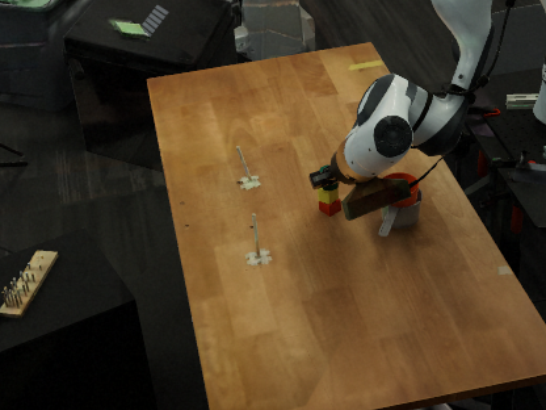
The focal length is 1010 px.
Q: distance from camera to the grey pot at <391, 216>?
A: Around 6.4 ft.
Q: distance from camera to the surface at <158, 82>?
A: Around 8.4 ft.
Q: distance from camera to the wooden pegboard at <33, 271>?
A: Around 7.7 ft.
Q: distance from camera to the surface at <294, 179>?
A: Around 7.1 ft.
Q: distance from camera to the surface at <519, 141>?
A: Around 7.4 ft.
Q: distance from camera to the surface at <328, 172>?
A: Around 6.3 ft.
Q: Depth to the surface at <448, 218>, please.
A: Around 6.6 ft.
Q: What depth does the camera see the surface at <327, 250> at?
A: Around 6.5 ft.
